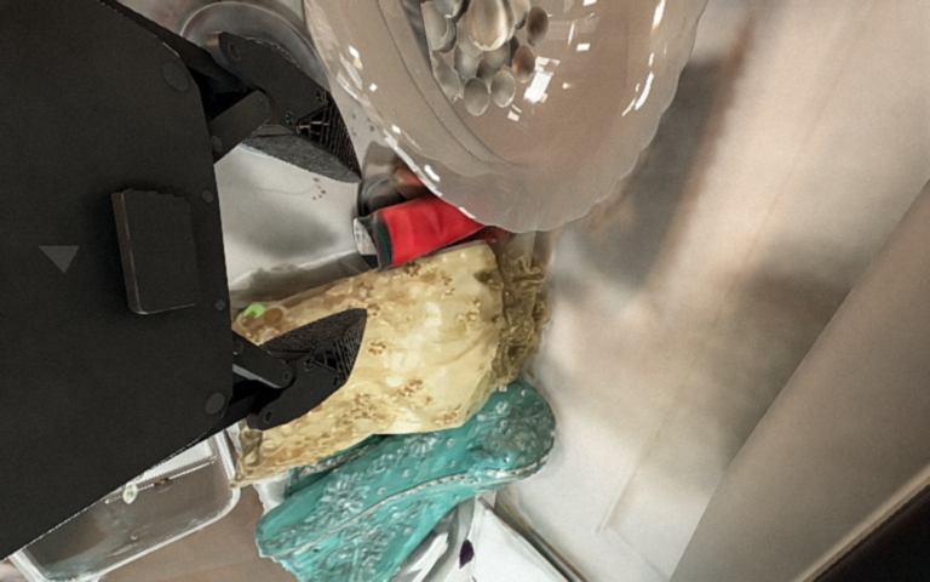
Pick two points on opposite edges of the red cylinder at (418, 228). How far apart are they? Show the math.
True size: about 4.4 cm
Opposite edges: (407, 201), (428, 253)
Size in the image = sqrt((428 - 407)^2 + (253 - 201)^2) = 56 px
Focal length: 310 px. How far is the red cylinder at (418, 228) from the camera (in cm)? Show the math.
Distance = focal length * true size / size in the image = 310 * 4.4 / 56 = 24.4 cm
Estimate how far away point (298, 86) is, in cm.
11.3
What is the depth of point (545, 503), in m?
0.551
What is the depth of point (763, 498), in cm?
12.0
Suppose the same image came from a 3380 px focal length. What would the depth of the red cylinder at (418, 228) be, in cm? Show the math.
Distance = focal length * true size / size in the image = 3380 * 4.4 / 56 = 265.6 cm
